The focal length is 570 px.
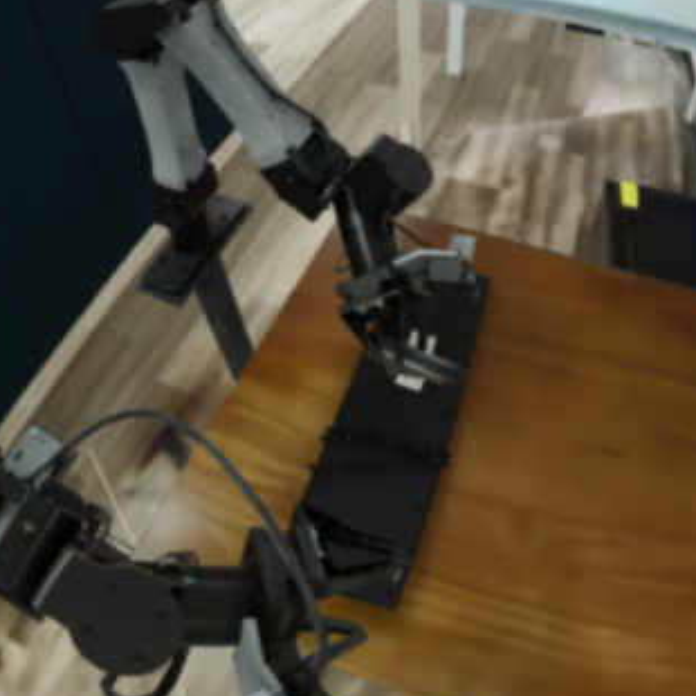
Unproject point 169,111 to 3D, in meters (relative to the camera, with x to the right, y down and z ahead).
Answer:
(-0.205, -0.263, 0.580)

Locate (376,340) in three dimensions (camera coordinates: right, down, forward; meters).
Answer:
(0.028, -0.008, 0.569)

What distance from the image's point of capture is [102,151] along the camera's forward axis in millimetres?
1520

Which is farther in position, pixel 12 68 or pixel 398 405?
pixel 12 68

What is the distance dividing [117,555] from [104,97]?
1.266m

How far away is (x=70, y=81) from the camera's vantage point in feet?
4.243

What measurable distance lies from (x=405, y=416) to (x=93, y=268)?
139.7 centimetres

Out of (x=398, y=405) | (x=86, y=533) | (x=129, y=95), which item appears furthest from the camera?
(x=129, y=95)

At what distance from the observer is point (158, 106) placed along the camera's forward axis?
0.572 m

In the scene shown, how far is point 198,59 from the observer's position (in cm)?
48.1

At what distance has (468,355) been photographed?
0.676m

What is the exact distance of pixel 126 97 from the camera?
1.525 m

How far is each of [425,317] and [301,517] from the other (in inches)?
12.25

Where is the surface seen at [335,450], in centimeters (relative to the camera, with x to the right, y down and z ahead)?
(-1.3, 11.0, 60.2)

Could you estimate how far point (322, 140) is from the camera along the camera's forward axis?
56.5 cm

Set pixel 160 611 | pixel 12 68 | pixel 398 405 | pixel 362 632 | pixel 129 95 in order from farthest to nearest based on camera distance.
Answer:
pixel 129 95 → pixel 12 68 → pixel 398 405 → pixel 362 632 → pixel 160 611

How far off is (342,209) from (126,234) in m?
1.430

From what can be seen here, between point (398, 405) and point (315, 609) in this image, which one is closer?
point (315, 609)

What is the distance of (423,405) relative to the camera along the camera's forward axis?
638mm

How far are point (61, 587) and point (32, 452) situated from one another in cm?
48.0

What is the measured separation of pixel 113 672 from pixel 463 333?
555 millimetres

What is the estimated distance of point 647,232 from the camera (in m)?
1.107

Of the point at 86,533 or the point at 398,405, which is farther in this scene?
the point at 398,405
